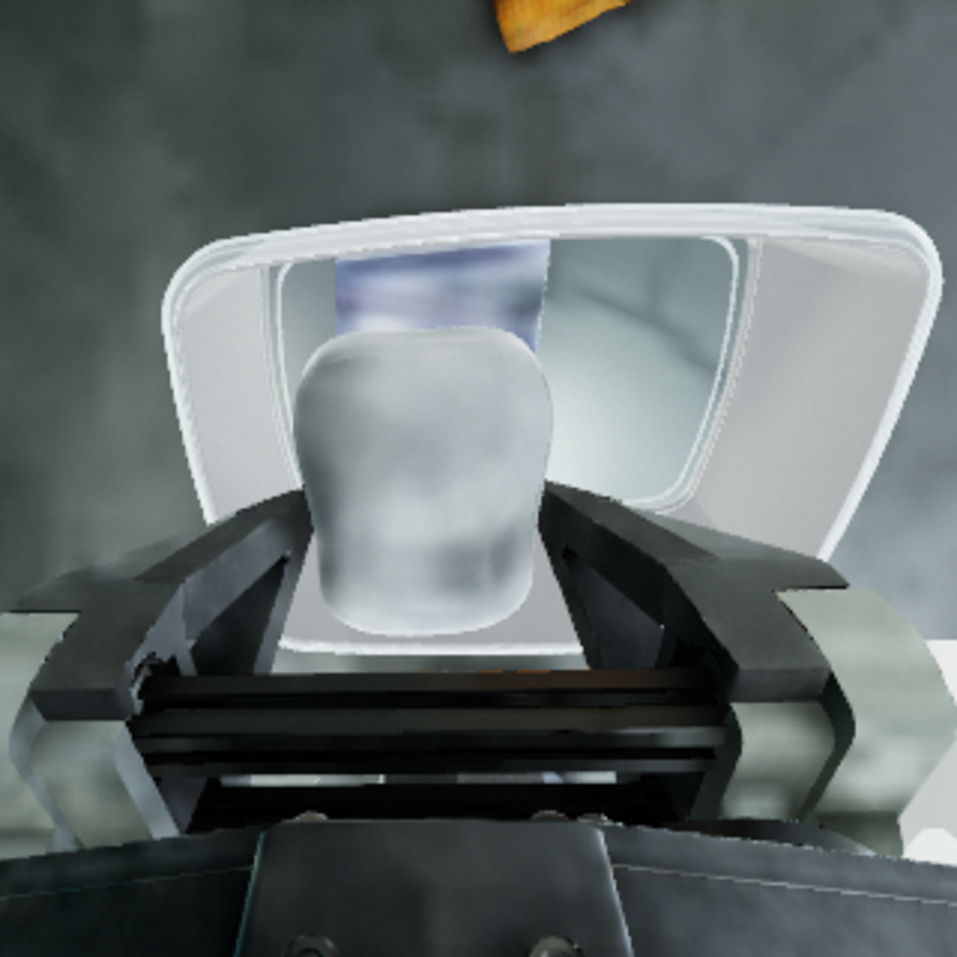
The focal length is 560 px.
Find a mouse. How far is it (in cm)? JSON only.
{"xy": [375, 465], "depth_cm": 12.1}
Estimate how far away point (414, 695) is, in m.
0.079
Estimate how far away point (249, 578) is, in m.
0.114
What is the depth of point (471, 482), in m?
0.122
